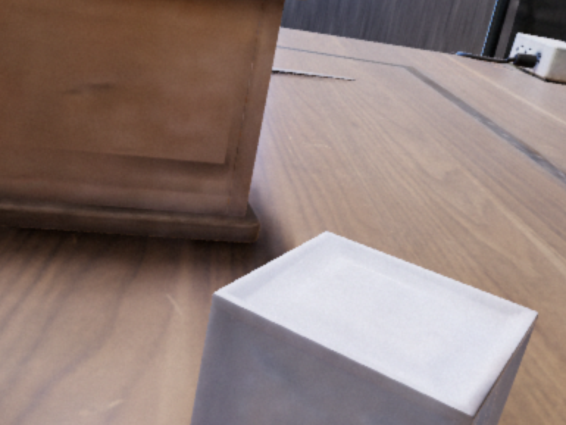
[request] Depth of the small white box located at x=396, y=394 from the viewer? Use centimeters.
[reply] About 13.0 cm
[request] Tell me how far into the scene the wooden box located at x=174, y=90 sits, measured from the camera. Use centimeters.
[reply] About 27.7 cm
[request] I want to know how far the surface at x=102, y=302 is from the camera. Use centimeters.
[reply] About 23.5 cm
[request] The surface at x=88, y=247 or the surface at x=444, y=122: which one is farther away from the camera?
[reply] The surface at x=444, y=122
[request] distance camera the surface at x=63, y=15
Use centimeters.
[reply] About 25.5 cm
